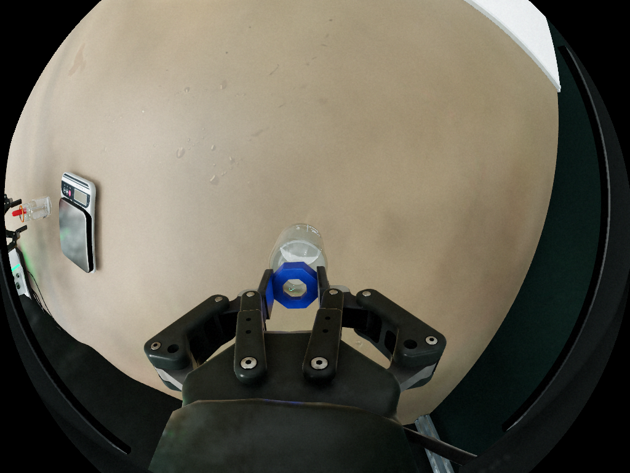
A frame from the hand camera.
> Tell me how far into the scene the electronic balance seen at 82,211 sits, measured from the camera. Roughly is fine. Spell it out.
ten inches
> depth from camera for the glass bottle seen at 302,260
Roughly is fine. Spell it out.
seven inches
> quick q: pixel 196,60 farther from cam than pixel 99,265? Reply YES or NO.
NO
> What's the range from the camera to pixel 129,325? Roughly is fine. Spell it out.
fourteen inches
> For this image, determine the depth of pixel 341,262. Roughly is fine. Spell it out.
thirteen inches
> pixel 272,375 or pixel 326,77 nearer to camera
pixel 272,375
